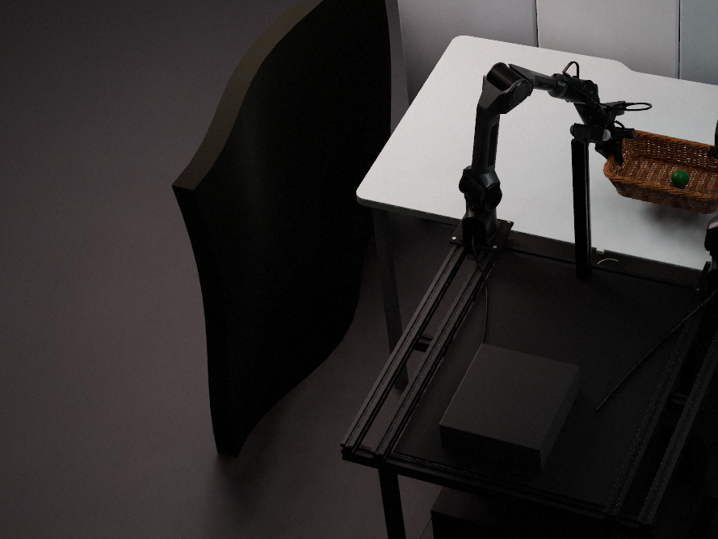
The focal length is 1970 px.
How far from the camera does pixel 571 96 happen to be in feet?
15.076

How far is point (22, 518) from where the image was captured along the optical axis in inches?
206.54

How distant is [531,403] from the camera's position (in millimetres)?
4230

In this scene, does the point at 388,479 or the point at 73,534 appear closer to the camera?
the point at 388,479

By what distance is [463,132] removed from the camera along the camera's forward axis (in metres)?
5.056

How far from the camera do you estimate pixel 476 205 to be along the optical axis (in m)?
4.621

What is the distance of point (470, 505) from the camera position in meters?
4.433

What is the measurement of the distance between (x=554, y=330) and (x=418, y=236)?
1.466 metres

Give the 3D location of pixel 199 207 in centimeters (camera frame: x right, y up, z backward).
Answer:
(-37.9, 14.8, -468.7)

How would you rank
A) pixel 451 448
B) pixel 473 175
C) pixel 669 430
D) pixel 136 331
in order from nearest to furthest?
pixel 451 448
pixel 473 175
pixel 669 430
pixel 136 331

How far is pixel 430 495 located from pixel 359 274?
84.7cm

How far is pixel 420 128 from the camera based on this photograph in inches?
200.16

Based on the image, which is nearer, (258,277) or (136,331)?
(258,277)

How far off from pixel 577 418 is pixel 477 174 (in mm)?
648

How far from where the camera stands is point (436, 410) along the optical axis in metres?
4.339

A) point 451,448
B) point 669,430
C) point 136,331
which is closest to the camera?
point 451,448

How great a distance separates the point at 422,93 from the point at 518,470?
4.445 feet

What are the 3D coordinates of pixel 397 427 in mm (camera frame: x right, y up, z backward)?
(84, -343, -4281)

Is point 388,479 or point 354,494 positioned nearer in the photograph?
point 388,479

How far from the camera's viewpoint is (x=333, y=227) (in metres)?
5.507

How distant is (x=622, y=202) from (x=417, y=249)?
3.836 ft

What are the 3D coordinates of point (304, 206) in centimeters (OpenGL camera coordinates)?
(-15.0, 17.2, -536.2)

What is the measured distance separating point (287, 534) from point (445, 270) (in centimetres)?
92.2
